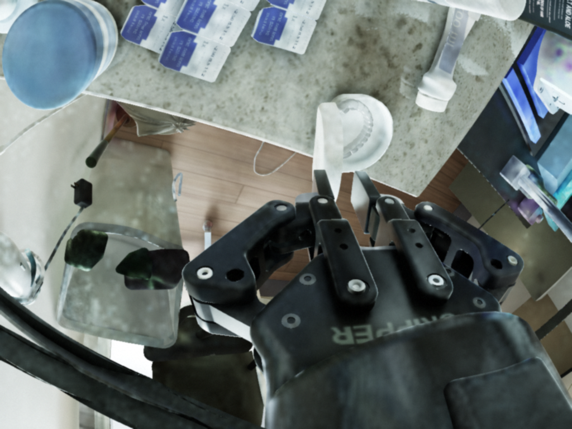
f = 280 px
The off-center distance of the toothpaste tube at (443, 71) from the gripper centerline is 4.6 inches right.
The off-center distance of pixel (161, 77) from the gripper centerline is 5.0 inches left.
The off-center distance of pixel (446, 89) from the gripper centerline is 4.5 inches right.
The forward offset of the toothpaste tube at (443, 71) from the gripper's fingertips along the gripper's axis is 3.8 inches.
The Euclidean distance from the gripper fingertips to pixel (322, 75) is 4.2 inches.
The gripper's remaining advance to be level with pixel (446, 89) is 3.2 inches.
